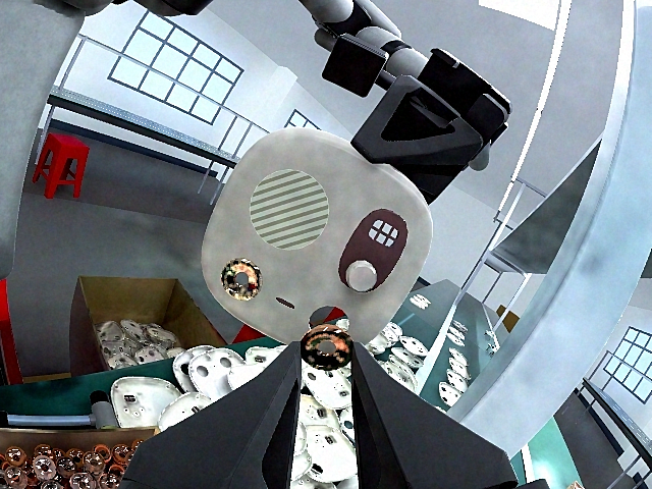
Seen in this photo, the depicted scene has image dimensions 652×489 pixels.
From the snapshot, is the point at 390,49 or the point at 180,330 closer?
the point at 390,49

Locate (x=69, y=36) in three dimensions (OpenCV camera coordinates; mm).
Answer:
(-213, -173, 129)

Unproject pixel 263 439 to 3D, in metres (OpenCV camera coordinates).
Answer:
(-0.013, 0.040, 0.050)

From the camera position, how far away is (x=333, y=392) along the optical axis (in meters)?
0.487

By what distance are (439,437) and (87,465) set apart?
0.901ft

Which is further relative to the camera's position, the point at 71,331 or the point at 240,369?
the point at 71,331

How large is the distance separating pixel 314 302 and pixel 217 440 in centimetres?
9.8

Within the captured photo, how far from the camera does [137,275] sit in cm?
163.7

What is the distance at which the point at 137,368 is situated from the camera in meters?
0.323

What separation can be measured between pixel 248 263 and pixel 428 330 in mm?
1300

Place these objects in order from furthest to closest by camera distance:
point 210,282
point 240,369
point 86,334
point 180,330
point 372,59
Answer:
point 180,330
point 86,334
point 240,369
point 372,59
point 210,282

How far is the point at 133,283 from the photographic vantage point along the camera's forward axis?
79.5cm

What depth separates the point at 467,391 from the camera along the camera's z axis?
0.139 metres

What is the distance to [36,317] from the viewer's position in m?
0.831

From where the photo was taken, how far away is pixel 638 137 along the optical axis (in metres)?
0.075

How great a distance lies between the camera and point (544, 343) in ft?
0.319

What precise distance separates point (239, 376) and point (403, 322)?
930mm
